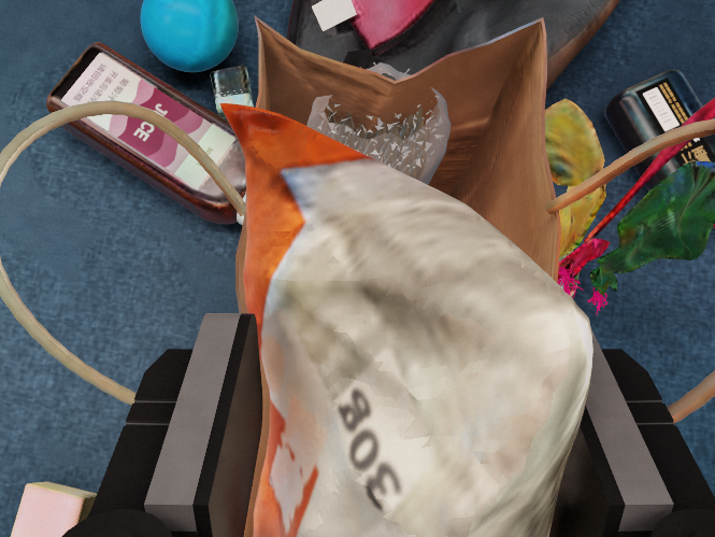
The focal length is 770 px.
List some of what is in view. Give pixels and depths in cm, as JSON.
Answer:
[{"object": "colourful decoration", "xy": [686, 213], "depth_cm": 34.4}, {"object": "blue ball", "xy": [190, 4], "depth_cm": 47.6}]

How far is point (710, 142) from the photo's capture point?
0.49 metres

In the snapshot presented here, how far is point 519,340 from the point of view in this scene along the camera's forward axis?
2.82 inches

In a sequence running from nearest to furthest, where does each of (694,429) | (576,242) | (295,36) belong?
1. (576,242)
2. (694,429)
3. (295,36)

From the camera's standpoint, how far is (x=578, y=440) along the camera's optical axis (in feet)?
0.29

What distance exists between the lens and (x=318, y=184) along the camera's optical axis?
0.12 m

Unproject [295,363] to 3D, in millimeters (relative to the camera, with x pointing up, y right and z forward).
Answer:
(-14, -9, 113)

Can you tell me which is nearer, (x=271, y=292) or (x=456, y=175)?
(x=271, y=292)

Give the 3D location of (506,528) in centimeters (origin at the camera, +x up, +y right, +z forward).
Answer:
(-2.8, 1.6, 8.3)

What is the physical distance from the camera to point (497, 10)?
0.51 metres

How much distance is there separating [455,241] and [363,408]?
0.93 inches

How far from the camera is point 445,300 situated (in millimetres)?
83

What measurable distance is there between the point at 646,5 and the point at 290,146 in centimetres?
50.8

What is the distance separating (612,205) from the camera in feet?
1.70

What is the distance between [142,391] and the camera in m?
0.10

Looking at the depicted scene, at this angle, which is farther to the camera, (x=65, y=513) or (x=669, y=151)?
(x=65, y=513)

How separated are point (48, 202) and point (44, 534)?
0.21 meters

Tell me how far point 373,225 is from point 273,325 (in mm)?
24
